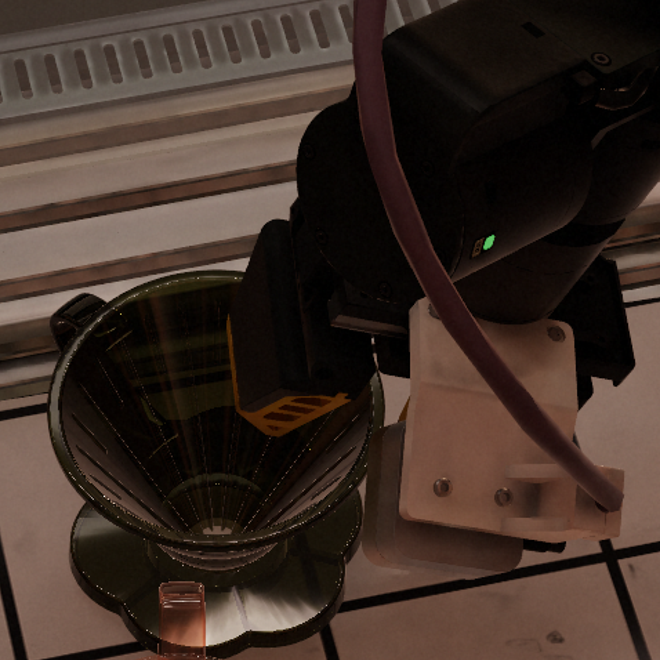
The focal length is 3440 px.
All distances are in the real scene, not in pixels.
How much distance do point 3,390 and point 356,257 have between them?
321 mm

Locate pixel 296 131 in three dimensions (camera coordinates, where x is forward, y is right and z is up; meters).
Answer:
(1.256, -0.012, 0.072)

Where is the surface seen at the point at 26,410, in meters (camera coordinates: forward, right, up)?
(1.181, -0.104, -0.028)

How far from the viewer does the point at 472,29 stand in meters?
0.908

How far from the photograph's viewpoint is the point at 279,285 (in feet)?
3.425

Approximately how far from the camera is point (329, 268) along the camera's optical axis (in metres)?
1.018

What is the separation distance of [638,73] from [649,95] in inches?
0.92

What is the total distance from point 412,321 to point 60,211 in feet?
0.886

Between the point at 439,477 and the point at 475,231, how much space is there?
108 millimetres

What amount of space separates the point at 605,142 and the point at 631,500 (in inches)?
9.56

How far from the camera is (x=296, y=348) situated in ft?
3.383

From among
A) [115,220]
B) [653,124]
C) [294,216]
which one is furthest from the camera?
[115,220]

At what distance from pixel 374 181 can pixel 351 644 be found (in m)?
0.263

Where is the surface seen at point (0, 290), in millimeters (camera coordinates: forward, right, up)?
(1220, -117, 14)

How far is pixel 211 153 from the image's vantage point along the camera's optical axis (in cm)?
124.9

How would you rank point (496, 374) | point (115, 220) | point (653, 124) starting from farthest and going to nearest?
point (115, 220) → point (653, 124) → point (496, 374)

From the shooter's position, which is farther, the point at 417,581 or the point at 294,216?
the point at 417,581

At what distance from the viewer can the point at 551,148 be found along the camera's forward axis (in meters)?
0.918

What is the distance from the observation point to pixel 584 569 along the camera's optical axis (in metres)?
1.148

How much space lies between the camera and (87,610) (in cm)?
113.4

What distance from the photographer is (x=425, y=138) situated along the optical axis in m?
0.890

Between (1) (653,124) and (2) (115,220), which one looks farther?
(2) (115,220)
